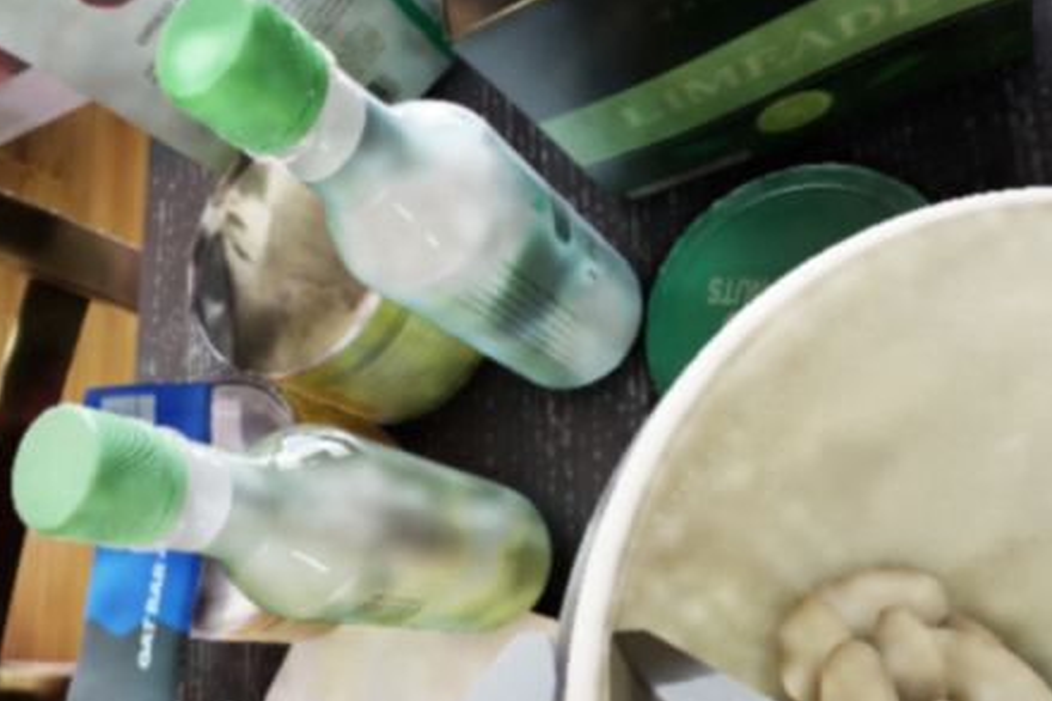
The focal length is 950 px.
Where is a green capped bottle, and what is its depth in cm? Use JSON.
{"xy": [347, 549], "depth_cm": 21.4}
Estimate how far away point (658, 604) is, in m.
0.127
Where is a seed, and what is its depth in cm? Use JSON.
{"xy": [821, 630], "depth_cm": 14.3}
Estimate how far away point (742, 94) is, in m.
0.250
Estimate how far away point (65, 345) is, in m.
0.763
